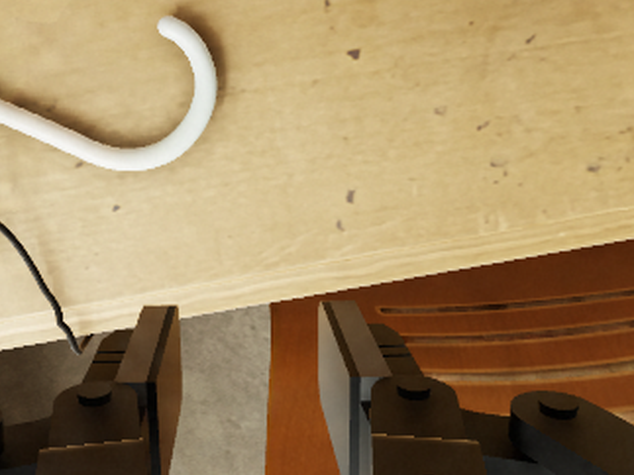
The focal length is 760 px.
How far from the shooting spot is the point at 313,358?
0.453 m

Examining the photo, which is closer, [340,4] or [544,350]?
[340,4]

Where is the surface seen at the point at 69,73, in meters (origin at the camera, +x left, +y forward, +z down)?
(0.088, 0.262, -0.058)

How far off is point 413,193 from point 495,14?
6.7 cm

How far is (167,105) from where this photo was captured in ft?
0.875

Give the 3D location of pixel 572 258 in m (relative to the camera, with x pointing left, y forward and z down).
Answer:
(-0.189, 0.603, 0.015)

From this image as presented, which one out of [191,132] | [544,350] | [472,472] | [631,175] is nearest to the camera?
[472,472]

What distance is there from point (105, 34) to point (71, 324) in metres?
0.110

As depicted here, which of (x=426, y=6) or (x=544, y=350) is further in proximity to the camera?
(x=544, y=350)

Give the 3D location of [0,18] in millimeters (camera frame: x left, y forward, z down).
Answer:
(111, 256, -77)

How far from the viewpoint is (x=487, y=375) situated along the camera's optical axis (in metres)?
0.464

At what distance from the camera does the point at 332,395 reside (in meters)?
0.140

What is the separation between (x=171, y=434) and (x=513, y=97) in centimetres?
18.7

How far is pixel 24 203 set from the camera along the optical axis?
0.271 metres

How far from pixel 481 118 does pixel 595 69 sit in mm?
41

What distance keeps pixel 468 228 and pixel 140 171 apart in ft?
0.394

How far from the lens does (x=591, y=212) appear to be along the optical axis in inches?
11.25

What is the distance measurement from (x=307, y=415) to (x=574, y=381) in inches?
6.29

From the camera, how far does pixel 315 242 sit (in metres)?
0.281

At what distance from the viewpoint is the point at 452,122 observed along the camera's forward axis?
0.275 metres

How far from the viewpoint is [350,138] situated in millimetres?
274

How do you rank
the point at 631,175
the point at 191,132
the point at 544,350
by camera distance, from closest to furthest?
the point at 191,132 → the point at 631,175 → the point at 544,350
